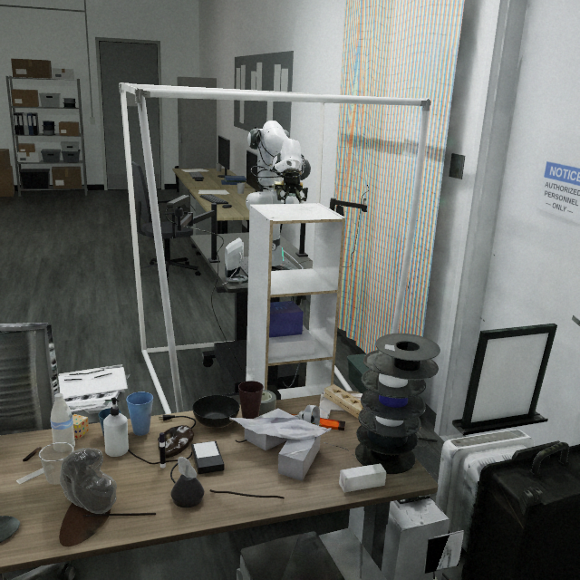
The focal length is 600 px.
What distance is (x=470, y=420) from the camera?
6.075ft

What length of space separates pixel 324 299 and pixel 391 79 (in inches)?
66.12

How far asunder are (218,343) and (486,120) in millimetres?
2177

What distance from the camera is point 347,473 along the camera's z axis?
1840 mm

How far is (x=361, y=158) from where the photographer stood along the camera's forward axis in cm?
404.8

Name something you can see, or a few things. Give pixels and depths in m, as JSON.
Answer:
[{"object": "black bowl", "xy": [225, 409], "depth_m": 2.240}, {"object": "crumpled white sheet", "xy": [302, 430], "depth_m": 1.997}, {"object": "filament spool", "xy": [372, 381], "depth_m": 1.941}, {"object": "white shelf cabinet", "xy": [290, 282], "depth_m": 2.530}]

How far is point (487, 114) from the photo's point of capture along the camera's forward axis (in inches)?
113.72

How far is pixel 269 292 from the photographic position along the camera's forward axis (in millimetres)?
2367

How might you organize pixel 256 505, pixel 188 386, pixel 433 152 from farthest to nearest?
pixel 188 386 > pixel 433 152 > pixel 256 505

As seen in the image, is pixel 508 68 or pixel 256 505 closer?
pixel 256 505

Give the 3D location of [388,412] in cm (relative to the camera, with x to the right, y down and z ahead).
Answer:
(30.9, 38.6, 189.4)

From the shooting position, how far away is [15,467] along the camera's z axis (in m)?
1.89

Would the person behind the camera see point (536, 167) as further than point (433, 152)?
No

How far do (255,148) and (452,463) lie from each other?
180.3 cm

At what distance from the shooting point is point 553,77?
262.8 centimetres

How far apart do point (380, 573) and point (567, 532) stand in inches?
27.54

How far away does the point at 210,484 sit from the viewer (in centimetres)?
184.7

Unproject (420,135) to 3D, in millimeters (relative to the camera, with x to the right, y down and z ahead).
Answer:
(636, -750, 2925)
